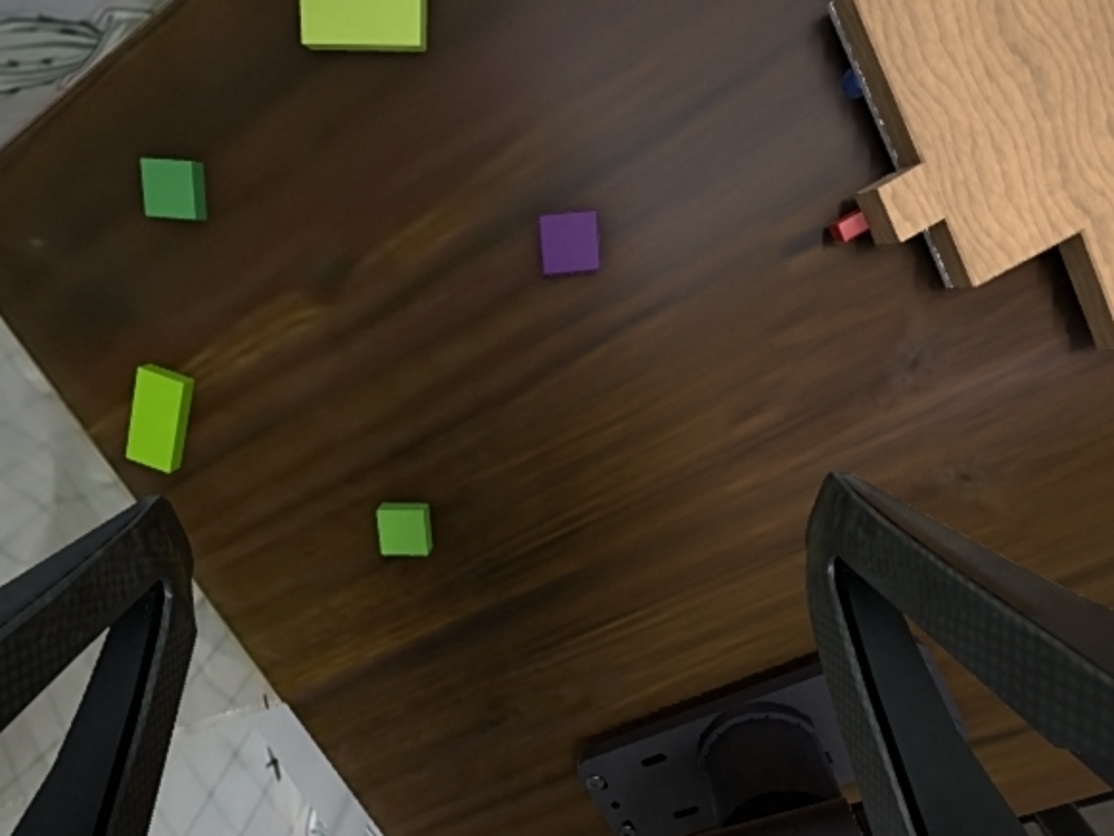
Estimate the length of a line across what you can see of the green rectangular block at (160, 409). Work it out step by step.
True size ≈ 5.8 cm
Endpoints: (152, 467), (166, 370)
Size in the image = √((166 − 152)² + (467 − 370)²) = 98 px
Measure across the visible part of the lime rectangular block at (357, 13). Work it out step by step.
True size ≈ 5.7 cm
Endpoints: (301, 13), (425, 13)
Size in the image = 425 − 301 = 124 px
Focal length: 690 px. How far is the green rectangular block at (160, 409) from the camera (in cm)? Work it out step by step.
Depth = focal length × true size / size in the image = 690 × 5.8 / 98 = 40.8 cm
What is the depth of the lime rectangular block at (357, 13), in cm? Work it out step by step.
Depth = focal length × true size / size in the image = 690 × 5.7 / 124 = 31.7 cm
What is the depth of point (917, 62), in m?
0.263
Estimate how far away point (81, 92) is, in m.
0.346
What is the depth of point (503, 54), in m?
0.314
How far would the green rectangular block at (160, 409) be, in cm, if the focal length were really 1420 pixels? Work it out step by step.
Depth = focal length × true size / size in the image = 1420 × 5.8 / 98 = 84.0 cm
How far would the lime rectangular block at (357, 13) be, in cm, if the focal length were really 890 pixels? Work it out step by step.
Depth = focal length × true size / size in the image = 890 × 5.7 / 124 = 40.9 cm
